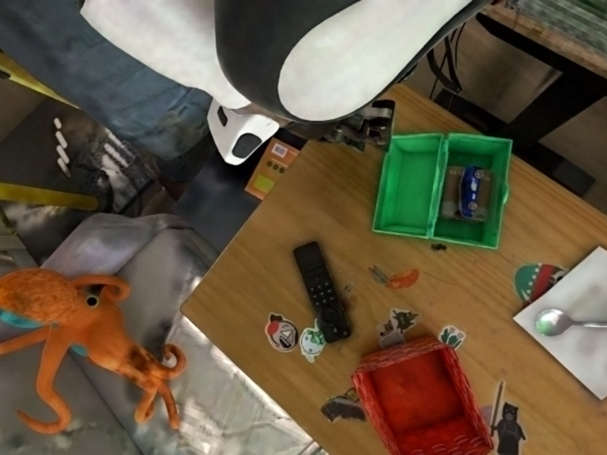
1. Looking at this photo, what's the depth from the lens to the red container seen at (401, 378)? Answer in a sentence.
The scene depth at the red container seen at (401, 378) is 522 mm.
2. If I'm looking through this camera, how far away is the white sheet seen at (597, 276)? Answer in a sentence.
The distance from the camera to the white sheet seen at (597, 276) is 481 mm.
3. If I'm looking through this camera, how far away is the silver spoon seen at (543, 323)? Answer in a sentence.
In camera coordinates, the silver spoon seen at (543, 323) has a depth of 482 mm.
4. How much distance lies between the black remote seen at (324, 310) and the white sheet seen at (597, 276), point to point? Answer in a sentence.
In the real scene, the black remote seen at (324, 310) and the white sheet seen at (597, 276) are separated by 363 mm, point to point.
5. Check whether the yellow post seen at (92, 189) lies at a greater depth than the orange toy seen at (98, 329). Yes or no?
Yes
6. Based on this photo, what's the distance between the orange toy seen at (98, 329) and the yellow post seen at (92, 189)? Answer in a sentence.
The real-world distance between the orange toy seen at (98, 329) and the yellow post seen at (92, 189) is approximately 898 mm.
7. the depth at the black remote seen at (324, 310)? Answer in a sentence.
Along the camera's viewing axis, the black remote seen at (324, 310) is 538 mm out.
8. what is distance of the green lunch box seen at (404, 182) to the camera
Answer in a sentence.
The estimated depth of the green lunch box seen at (404, 182) from the camera is 536 mm.
